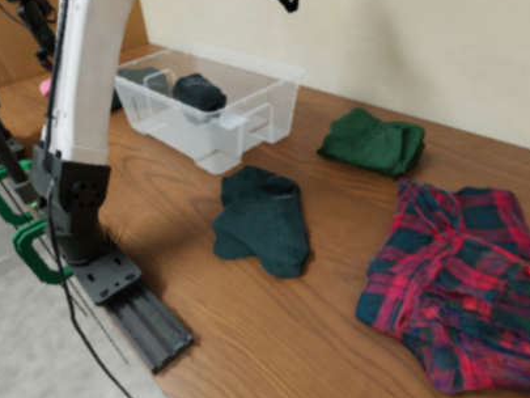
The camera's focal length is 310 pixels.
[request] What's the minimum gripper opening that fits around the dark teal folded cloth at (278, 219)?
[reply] Roughly 13.8 cm.
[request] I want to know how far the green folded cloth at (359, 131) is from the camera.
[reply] Roughly 61.7 cm.
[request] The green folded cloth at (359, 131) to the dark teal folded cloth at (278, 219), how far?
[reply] Roughly 29.8 cm.
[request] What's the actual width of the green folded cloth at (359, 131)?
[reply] Roughly 17.3 cm.
